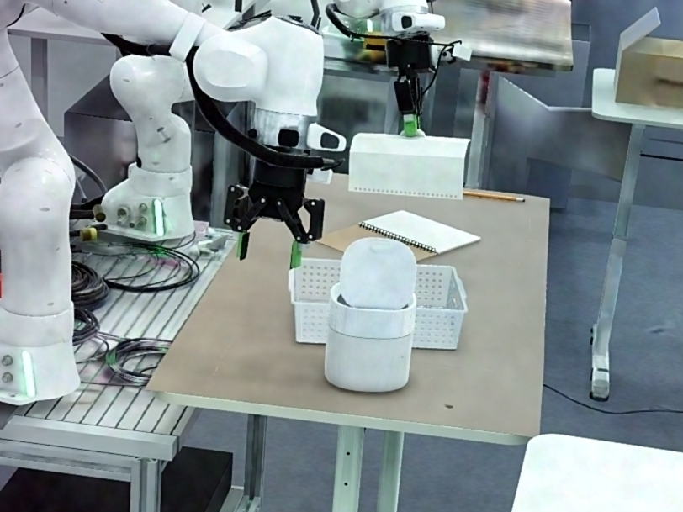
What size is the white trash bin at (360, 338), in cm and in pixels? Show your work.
True span ≈ 24.1 cm
Edge pixels: (365, 391), (378, 238)
Span in the image = sqrt((378 - 365)^2 + (391 - 238)^2) = 154 px
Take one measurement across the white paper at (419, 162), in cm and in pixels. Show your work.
True span ≈ 20.9 cm
Edge pixels: (350, 157), (464, 166)
Span in the image = sqrt((464 - 350)^2 + (166 - 157)^2) = 114 px
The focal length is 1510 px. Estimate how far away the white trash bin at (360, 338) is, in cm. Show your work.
Depth = focal length * true span / span in the image = 1510 * 24.1 / 154 = 236.3 cm
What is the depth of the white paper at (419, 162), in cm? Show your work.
Depth = focal length * true span / span in the image = 1510 * 20.9 / 114 = 276.8 cm
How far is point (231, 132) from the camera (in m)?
2.159
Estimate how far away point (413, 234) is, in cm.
302.2
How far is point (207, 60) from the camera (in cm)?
211.0
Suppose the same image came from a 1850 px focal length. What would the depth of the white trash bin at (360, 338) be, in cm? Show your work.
Depth = focal length * true span / span in the image = 1850 * 24.1 / 154 = 289.5 cm
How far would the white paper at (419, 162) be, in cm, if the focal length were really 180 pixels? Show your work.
Depth = focal length * true span / span in the image = 180 * 20.9 / 114 = 33.0 cm
